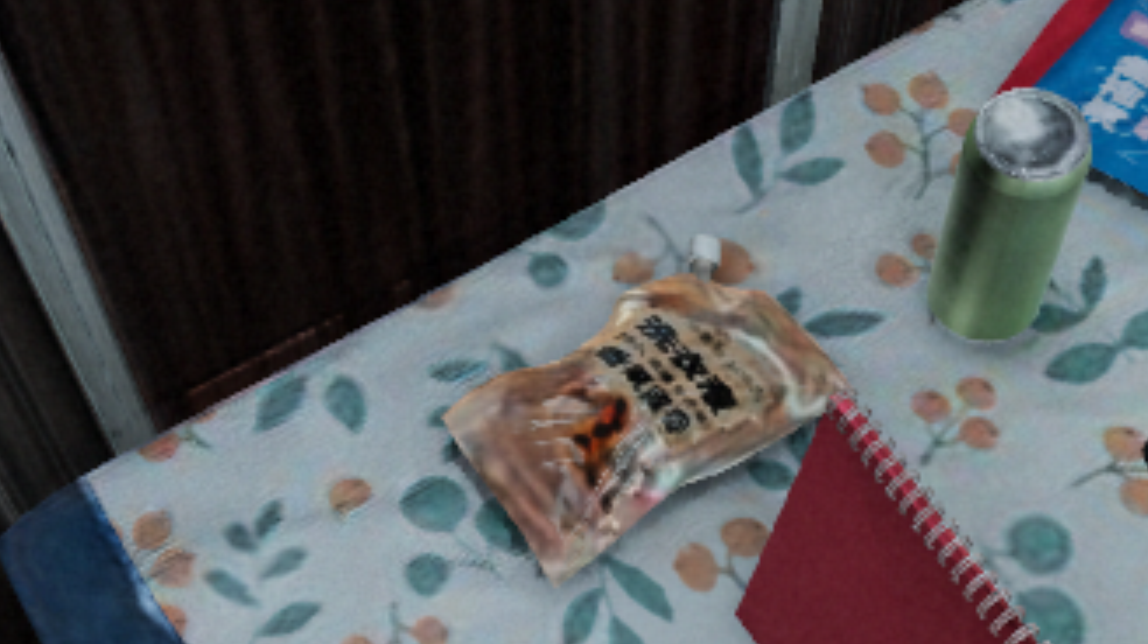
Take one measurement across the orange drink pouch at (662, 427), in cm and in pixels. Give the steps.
Actual size ≈ 8.8 cm
Edge pixels: (600, 332), (696, 479)
Size in the image = sqrt((696 - 600)^2 + (479 - 332)^2) = 176 px
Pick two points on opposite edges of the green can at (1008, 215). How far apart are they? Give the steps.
Actual size ≈ 5.3 cm
Edge pixels: (948, 196), (1063, 234)
Size in the image = sqrt((1063 - 948)^2 + (234 - 196)^2) = 121 px
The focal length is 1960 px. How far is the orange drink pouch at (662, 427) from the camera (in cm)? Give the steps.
Depth = focal length * actual size / size in the image = 1960 * 8.8 / 176 = 98.0 cm
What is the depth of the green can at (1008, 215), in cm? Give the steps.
Depth = focal length * actual size / size in the image = 1960 * 5.3 / 121 = 85.9 cm
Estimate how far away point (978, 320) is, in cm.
93.7
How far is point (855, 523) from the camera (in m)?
0.78
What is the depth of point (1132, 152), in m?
0.98
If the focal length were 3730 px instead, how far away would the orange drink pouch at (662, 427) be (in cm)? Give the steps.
Depth = focal length * actual size / size in the image = 3730 * 8.8 / 176 = 186.5 cm
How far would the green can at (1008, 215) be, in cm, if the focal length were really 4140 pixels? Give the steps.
Depth = focal length * actual size / size in the image = 4140 * 5.3 / 121 = 181.3 cm
